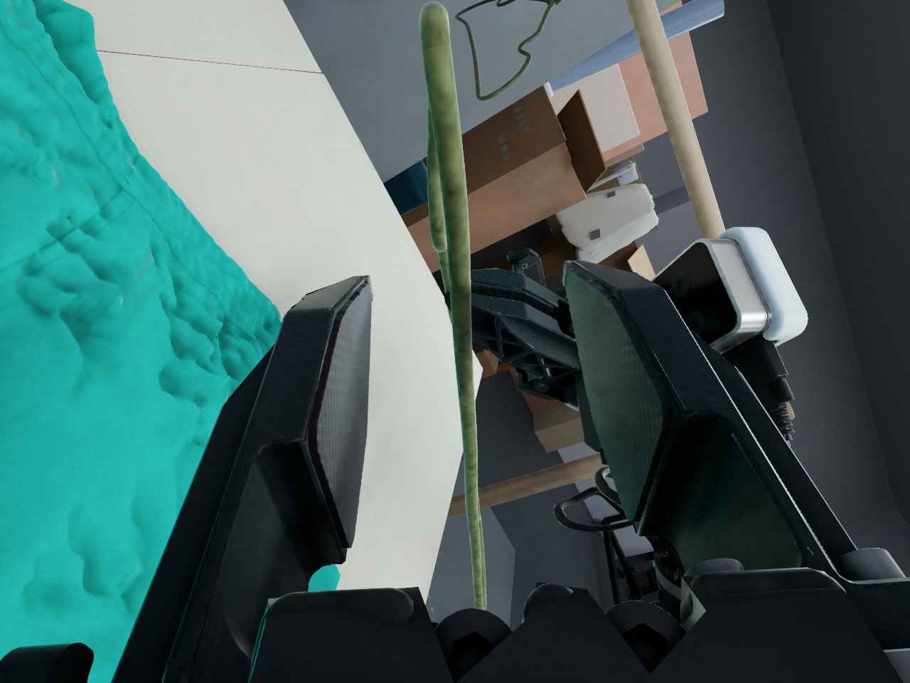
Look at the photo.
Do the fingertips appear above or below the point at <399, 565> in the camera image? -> Above
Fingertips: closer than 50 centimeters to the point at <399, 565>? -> Yes
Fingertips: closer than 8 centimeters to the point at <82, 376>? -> No
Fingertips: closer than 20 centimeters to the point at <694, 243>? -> Yes
